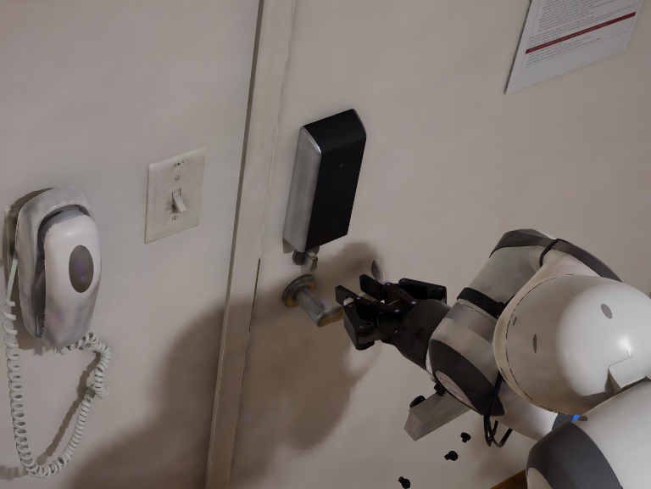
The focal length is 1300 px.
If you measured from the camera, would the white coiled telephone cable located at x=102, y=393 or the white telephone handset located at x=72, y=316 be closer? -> The white telephone handset.
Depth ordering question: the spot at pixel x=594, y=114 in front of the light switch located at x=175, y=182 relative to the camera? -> No.
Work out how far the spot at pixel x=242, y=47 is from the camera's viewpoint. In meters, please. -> 1.30 m.
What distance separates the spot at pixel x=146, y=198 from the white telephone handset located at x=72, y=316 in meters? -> 0.16 m.
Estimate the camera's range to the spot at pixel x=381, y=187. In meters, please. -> 1.62 m.
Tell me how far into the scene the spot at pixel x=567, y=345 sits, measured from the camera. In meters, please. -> 0.93 m.
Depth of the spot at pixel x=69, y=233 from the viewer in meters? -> 1.21 m.
